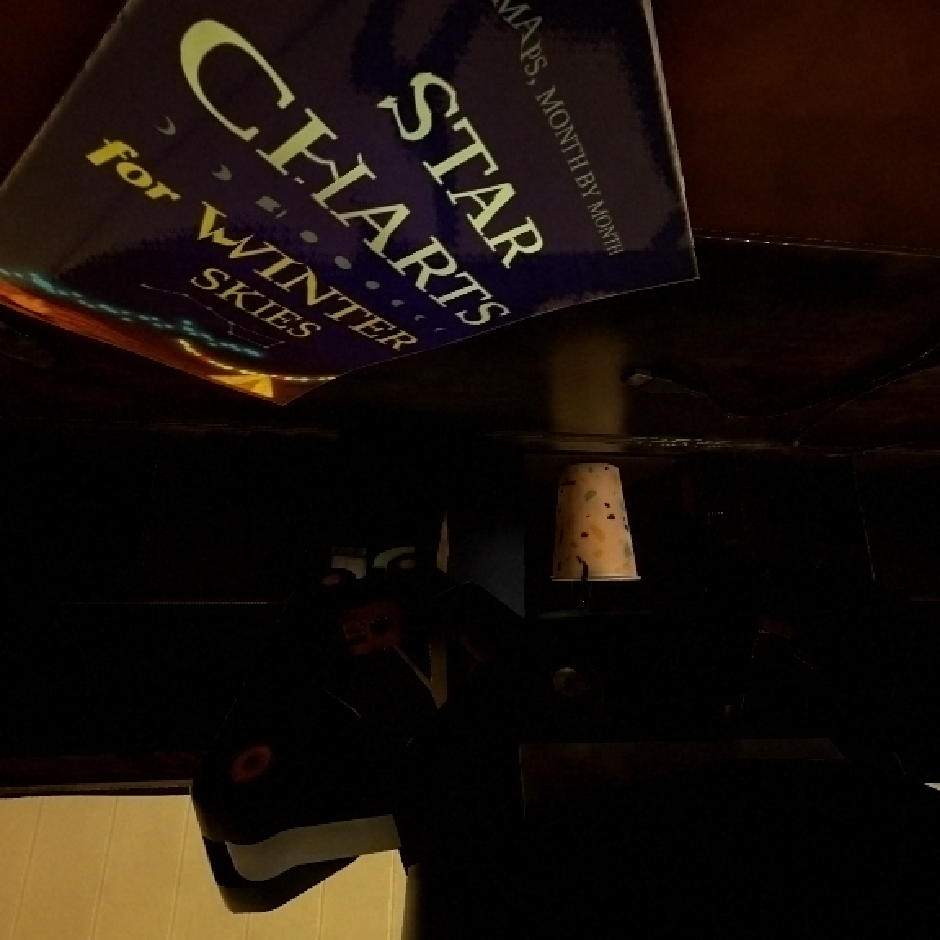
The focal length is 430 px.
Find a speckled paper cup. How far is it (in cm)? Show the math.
Location: (599, 519)
Endpoints: (595, 463), (595, 580)
Size in pixels = 580 − 463 = 117 px
Real size ≈ 11.1 cm
Depth = focal length × real size / size in pixels = 430 × 11.1 / 117 = 40.8 cm
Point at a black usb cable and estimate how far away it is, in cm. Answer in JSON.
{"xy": [634, 376], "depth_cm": 24.0}
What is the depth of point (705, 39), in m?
0.10
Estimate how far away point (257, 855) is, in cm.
6.3
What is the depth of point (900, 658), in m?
0.09
